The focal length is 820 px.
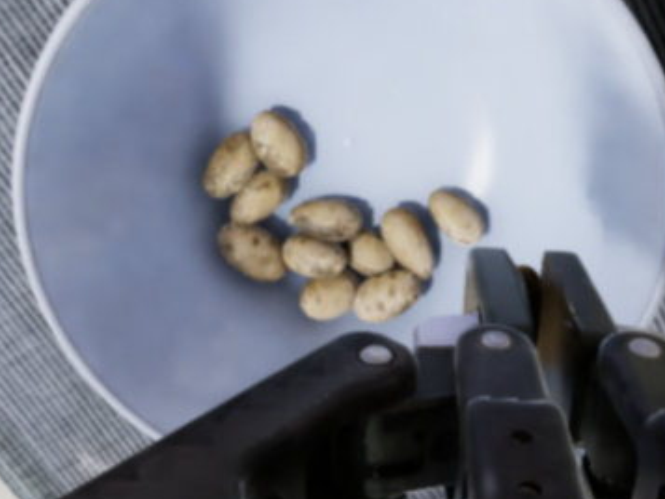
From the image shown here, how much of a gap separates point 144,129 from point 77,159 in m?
0.027

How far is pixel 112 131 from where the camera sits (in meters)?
0.216

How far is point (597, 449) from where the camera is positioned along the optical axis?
12.7cm

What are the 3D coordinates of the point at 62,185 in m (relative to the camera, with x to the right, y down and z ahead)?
(-0.066, -0.016, 0.201)

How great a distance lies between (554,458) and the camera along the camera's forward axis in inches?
3.53

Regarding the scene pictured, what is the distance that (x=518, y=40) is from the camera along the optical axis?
0.705 feet

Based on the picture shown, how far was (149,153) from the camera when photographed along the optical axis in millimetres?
231

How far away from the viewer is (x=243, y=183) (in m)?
0.242

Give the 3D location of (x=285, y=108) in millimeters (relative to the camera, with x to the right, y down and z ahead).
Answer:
(-14, -42, 242)

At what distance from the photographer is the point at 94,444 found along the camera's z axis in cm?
30.0

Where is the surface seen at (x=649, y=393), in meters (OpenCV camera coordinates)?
(0.043, 0.019, 0.110)

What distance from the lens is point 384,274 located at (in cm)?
24.9

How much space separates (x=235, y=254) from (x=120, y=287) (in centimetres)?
3.7

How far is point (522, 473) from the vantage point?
0.088 meters
